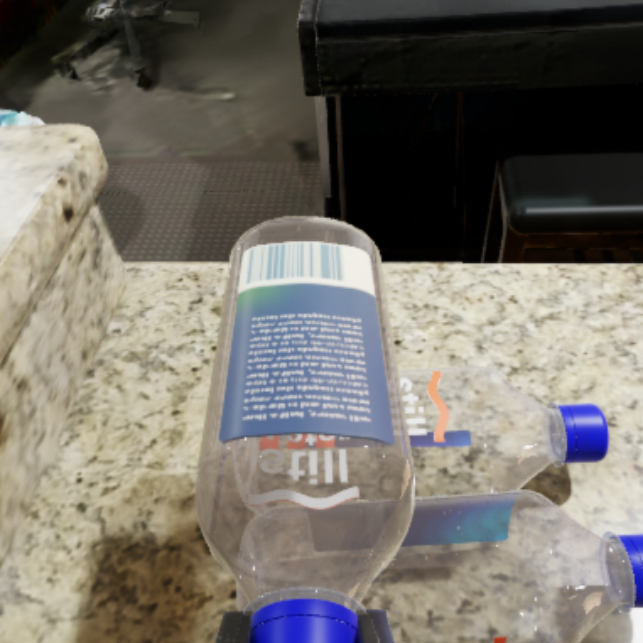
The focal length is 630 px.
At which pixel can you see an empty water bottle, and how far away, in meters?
(314, 353), 0.192 meters

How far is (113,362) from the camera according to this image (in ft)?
1.369

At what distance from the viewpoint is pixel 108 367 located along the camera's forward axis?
0.414 m

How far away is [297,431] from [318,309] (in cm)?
5.3

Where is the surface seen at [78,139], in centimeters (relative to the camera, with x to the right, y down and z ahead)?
(-15.2, -11.2, 39.3)

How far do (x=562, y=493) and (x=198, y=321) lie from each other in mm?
256

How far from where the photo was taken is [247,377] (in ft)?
0.609

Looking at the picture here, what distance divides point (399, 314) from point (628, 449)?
0.160 m

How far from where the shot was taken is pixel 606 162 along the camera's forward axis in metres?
1.201

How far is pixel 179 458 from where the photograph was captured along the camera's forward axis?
1.178ft

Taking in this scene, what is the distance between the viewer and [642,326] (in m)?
0.403

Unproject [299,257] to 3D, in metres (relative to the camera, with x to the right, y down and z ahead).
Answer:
(-0.009, -0.023, 0.232)

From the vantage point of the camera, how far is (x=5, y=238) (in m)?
0.325

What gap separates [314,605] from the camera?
5.88 inches
